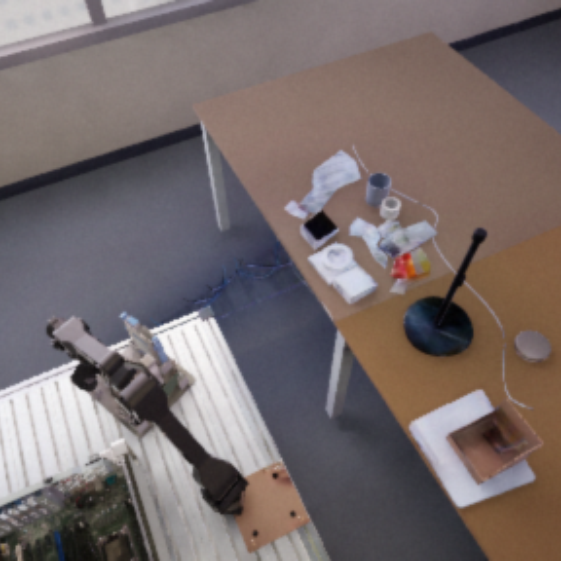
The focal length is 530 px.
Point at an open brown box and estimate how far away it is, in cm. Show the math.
Position in the image: (486, 454)
Opposite edges: (461, 462), (525, 422)
Size in the image = √((525 − 461)² + (462 − 422)²) = 75 px
True size ≈ 18.2 cm
Depth = focal length × true size ÷ size in the image = 530 × 18.2 ÷ 75 = 128.6 cm
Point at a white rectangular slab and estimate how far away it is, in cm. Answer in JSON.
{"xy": [433, 448], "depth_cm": 135.3}
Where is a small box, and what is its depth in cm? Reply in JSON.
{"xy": [361, 285], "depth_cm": 162.3}
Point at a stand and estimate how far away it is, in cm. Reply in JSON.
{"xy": [423, 326], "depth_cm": 154.8}
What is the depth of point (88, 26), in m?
2.480
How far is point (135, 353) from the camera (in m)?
1.457
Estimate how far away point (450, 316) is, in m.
1.565
